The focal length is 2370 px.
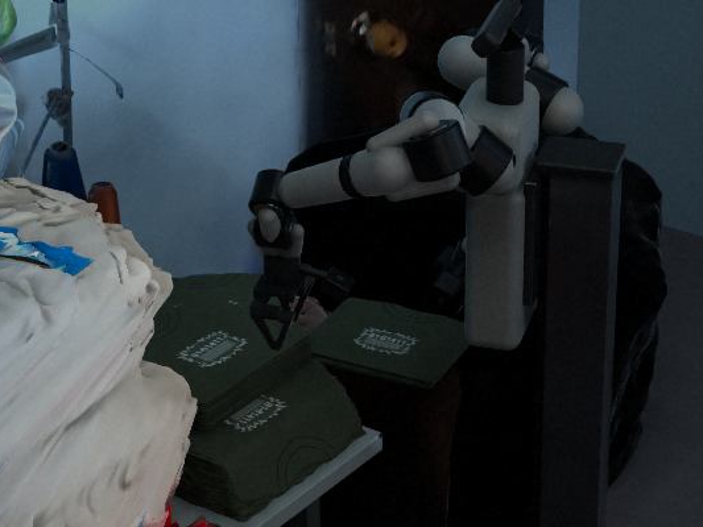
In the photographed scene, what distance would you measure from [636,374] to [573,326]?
1248mm

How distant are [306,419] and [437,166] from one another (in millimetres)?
667

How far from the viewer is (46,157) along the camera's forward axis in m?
4.192

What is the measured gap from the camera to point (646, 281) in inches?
194.18

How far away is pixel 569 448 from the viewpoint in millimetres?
3937

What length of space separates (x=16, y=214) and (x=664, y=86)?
2.985 metres

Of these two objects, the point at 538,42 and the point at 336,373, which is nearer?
the point at 538,42

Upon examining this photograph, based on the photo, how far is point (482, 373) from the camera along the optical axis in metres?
4.643

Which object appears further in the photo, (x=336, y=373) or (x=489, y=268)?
(x=336, y=373)

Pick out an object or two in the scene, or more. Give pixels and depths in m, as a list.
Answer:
- thread stand (57, 107): 4.238 m

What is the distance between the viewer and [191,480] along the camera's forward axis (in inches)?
146.60

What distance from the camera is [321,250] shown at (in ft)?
16.146

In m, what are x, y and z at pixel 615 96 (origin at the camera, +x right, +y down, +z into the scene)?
(0.687, -0.434, 6.183)

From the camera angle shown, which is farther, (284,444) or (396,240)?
(396,240)

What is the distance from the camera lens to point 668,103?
609.3cm

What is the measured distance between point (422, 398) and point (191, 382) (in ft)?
2.402

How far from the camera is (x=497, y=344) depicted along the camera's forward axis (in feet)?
12.619

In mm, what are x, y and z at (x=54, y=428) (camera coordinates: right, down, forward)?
(-419, 234, 3350)
